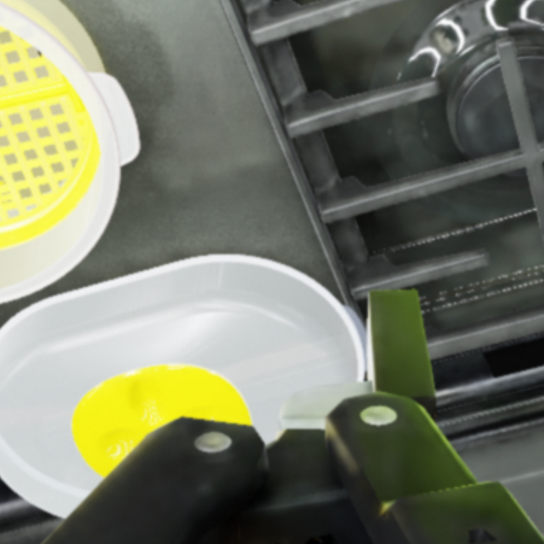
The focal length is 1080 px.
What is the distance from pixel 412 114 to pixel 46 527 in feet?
1.248

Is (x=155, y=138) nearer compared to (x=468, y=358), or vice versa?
(x=155, y=138)

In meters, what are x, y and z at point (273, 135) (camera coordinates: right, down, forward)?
(0.001, -0.075, 0.590)

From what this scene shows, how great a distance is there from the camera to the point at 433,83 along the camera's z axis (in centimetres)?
56.0

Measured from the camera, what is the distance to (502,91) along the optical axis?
1.984 feet

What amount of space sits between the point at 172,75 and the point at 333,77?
11.5 centimetres

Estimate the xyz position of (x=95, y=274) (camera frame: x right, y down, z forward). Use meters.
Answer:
(-0.104, 0.002, 0.648)

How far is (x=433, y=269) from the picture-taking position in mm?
631

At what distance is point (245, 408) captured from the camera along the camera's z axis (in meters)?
0.636

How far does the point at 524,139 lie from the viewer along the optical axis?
57.9 centimetres

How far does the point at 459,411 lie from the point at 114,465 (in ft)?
0.729

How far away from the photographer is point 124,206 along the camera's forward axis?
619 millimetres

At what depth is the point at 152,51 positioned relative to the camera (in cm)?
56.1

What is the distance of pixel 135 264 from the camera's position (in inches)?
25.33

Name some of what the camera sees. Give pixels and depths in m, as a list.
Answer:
- yellow steamer basket (39, 98): 0.556 m

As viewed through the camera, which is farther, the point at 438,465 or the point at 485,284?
the point at 485,284

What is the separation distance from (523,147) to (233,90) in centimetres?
16.0

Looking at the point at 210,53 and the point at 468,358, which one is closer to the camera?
the point at 210,53
